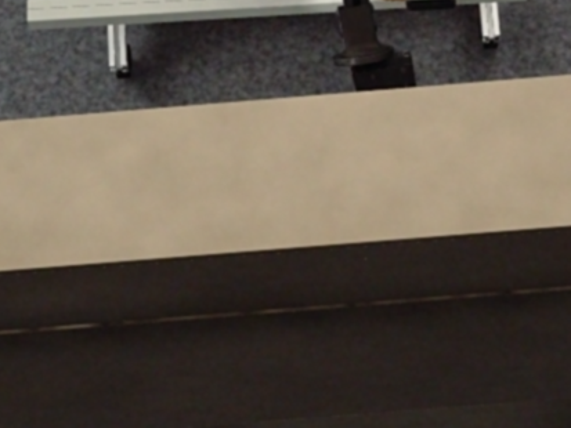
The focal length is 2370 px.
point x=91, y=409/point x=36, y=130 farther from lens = point x=91, y=409
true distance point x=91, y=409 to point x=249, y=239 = 39 cm
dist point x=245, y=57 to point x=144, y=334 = 111 cm
